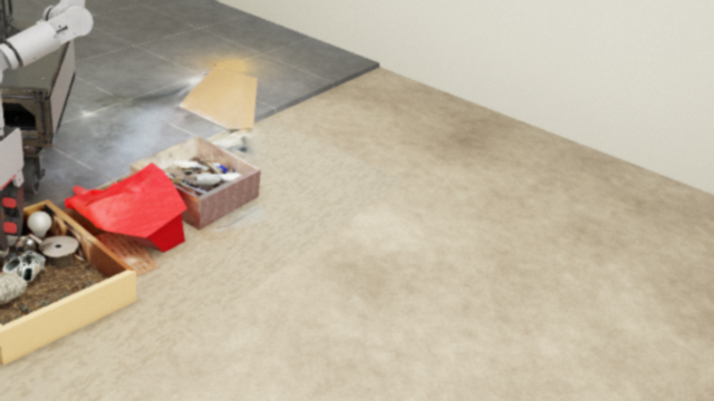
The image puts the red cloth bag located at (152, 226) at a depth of 2.0 m.
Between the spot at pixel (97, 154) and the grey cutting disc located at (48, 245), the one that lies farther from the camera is the spot at pixel (97, 154).
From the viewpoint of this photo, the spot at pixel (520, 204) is 2.7 m away.
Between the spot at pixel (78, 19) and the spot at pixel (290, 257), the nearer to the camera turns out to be the spot at pixel (78, 19).
